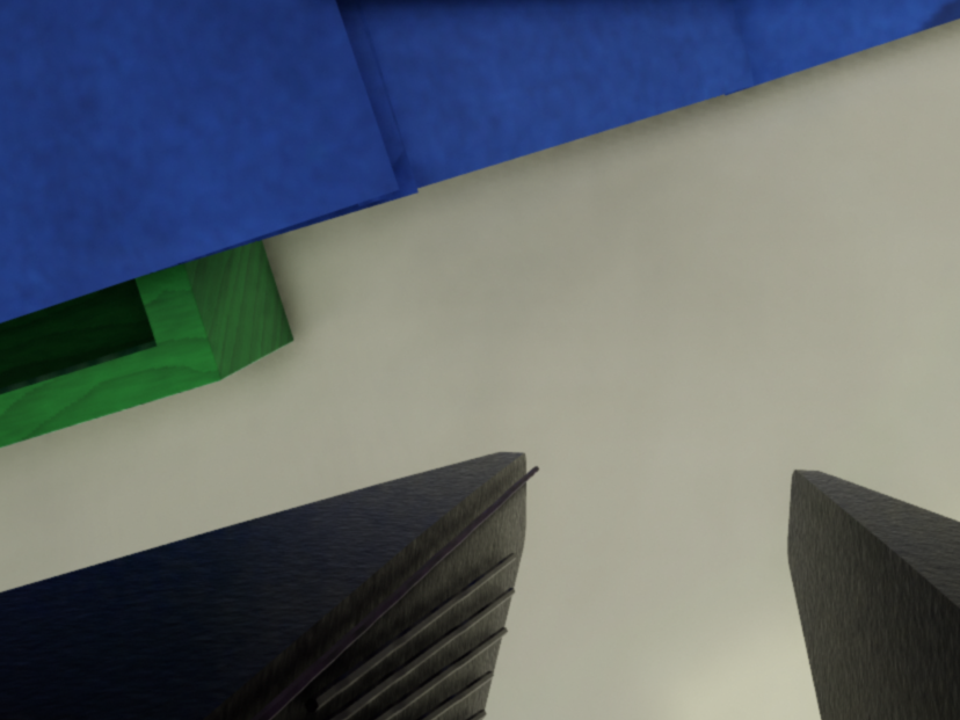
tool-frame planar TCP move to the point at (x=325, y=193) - 2 in to the left; 1 in up
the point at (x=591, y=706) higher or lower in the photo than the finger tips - lower
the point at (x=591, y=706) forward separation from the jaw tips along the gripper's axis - 3 in
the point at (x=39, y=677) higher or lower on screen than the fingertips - lower
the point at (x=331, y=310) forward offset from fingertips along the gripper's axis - 3 in
